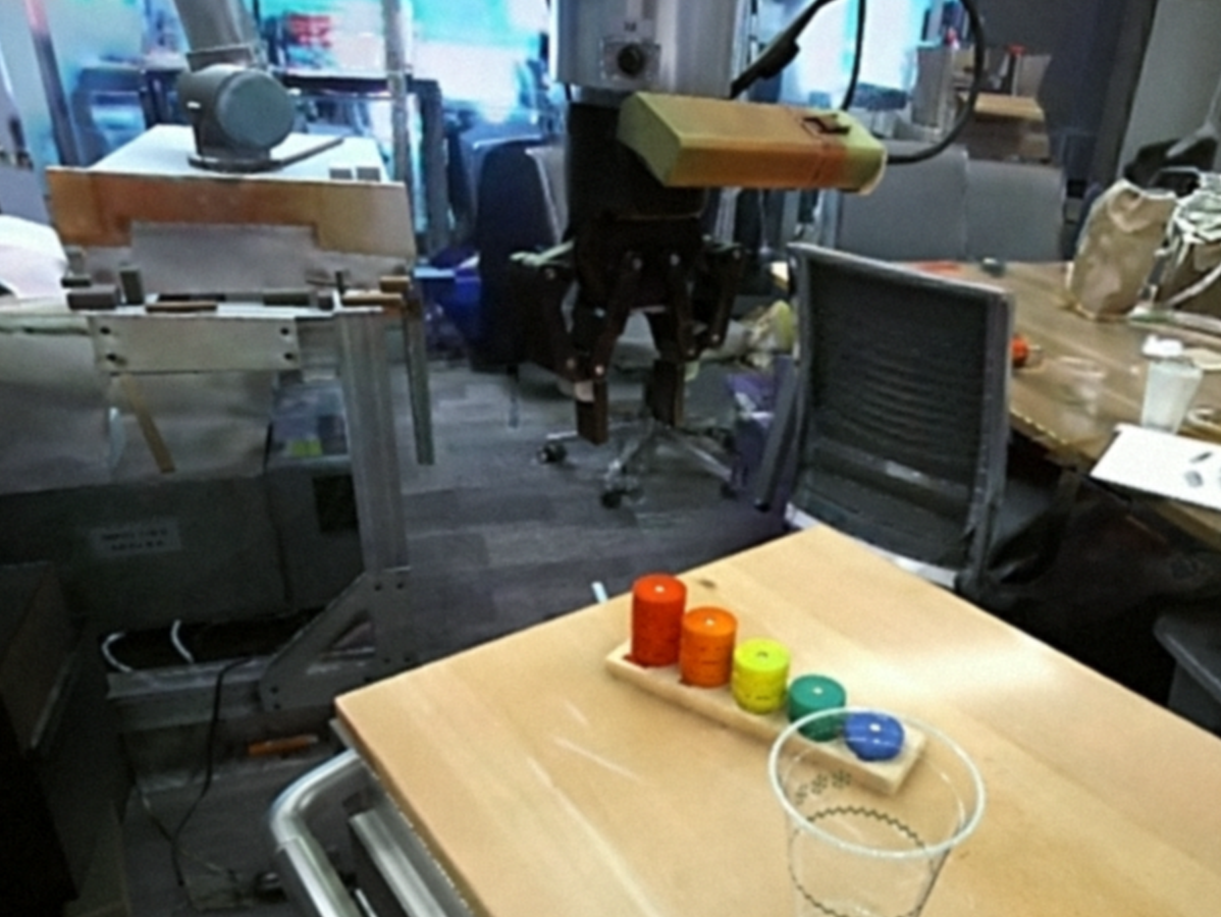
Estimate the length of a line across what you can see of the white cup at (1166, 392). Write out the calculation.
Real size: about 13.6 cm
Endpoints: (1152, 429), (1181, 355)
Size in the image = sqrt((1181 - 1152)^2 + (429 - 355)^2) = 79 px
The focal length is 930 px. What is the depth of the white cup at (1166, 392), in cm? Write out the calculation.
Distance = focal length * real size / size in the image = 930 * 13.6 / 79 = 160.1 cm
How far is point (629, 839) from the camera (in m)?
0.513
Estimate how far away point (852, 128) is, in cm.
44.8
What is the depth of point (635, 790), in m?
0.547
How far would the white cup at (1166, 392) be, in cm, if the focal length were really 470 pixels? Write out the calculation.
Distance = focal length * real size / size in the image = 470 * 13.6 / 79 = 80.9 cm
